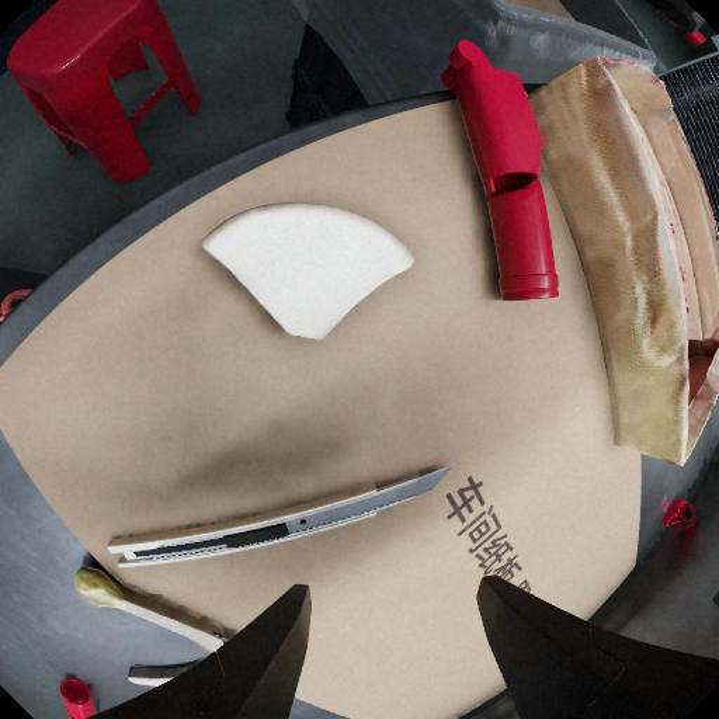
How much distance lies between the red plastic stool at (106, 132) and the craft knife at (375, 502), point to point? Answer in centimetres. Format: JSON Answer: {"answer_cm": 89.5}
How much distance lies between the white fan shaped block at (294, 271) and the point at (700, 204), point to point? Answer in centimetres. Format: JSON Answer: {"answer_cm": 31.7}
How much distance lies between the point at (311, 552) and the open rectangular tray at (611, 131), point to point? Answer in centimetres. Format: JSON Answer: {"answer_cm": 23.5}
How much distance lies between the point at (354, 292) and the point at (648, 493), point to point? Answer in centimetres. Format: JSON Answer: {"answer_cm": 35.4}
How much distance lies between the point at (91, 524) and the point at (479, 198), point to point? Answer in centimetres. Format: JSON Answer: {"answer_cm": 23.0}
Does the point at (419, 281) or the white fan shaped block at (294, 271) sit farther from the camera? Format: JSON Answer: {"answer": "point at (419, 281)"}
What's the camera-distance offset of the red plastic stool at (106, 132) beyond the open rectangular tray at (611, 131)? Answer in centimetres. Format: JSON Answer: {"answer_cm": 38.6}
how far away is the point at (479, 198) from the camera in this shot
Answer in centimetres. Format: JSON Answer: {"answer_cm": 13.3}
